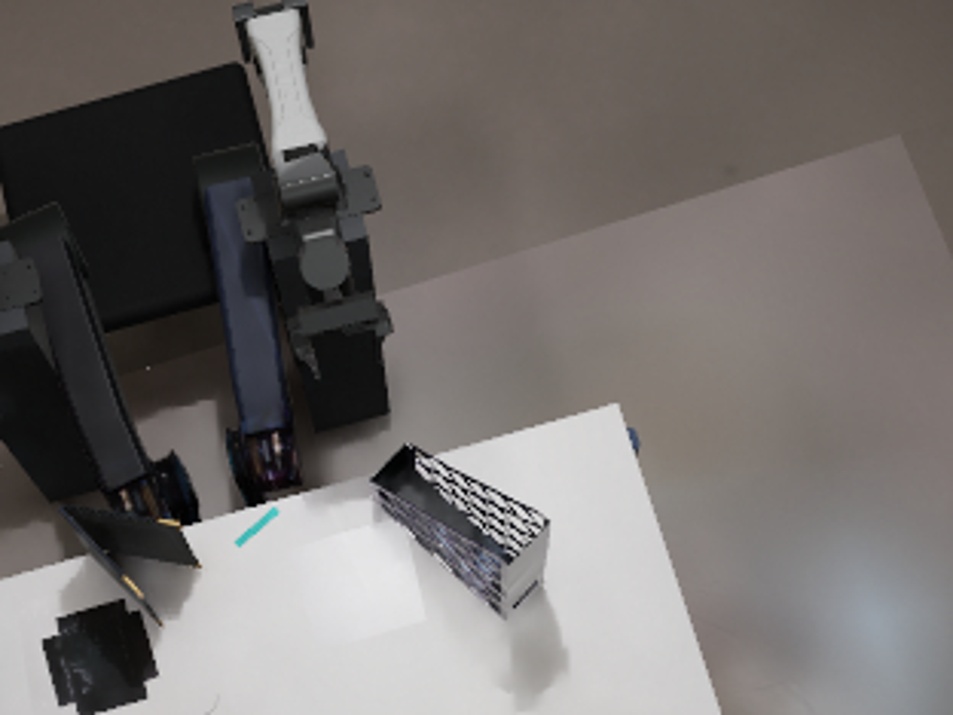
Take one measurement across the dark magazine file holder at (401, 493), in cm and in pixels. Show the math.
True size: about 25.7 cm
Opposite edges: (395, 452), (540, 583)
Size in the image = sqrt((540 - 395)^2 + (583 - 452)^2) = 195 px
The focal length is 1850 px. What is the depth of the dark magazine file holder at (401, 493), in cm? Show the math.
Depth = focal length * true size / size in the image = 1850 * 25.7 / 195 = 243.8 cm
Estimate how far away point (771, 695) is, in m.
3.12
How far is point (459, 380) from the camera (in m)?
3.33
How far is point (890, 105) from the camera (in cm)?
334.9
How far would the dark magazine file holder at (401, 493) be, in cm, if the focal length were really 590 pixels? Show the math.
Depth = focal length * true size / size in the image = 590 * 25.7 / 195 = 77.8 cm
